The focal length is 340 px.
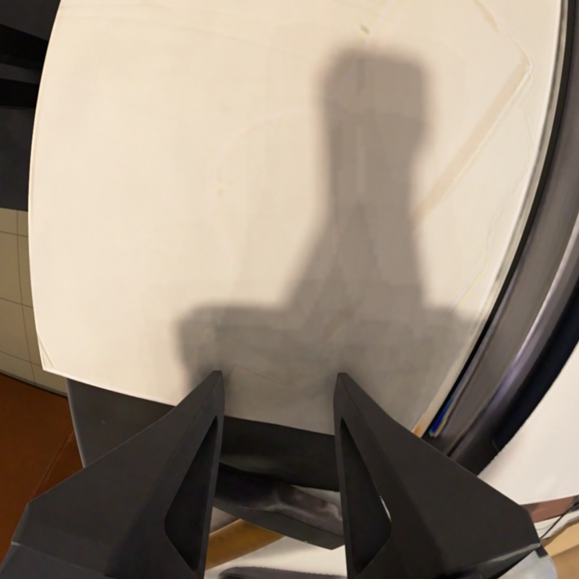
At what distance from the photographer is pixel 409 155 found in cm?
8.7

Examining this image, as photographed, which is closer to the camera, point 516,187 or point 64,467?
point 516,187

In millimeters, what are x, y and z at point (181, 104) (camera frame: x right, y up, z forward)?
(-28, 50, 79)

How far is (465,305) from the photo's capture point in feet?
0.35

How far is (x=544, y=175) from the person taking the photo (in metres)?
0.09

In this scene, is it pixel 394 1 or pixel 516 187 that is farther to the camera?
pixel 516 187

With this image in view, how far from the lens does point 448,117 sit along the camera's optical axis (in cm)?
8.3

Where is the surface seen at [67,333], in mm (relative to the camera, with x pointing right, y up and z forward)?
(-80, -15, 104)

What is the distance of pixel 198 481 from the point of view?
0.09 meters

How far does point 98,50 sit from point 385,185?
9.2 centimetres

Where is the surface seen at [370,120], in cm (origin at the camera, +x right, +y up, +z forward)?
(2.2, 4.6, 8.3)

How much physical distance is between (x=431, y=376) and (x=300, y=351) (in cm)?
5.1

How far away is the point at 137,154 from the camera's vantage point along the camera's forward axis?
8.4 cm

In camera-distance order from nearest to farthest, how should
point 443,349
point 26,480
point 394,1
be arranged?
point 394,1
point 443,349
point 26,480

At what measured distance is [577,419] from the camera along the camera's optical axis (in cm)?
9.0

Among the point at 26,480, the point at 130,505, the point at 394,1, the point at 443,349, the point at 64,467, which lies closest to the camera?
the point at 130,505

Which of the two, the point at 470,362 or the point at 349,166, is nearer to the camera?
the point at 349,166

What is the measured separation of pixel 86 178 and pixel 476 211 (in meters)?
0.12

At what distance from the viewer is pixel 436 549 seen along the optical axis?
35 millimetres

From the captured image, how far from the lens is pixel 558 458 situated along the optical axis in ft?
0.33

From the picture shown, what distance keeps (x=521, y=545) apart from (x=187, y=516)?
0.08 m

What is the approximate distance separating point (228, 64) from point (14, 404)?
1.39 metres
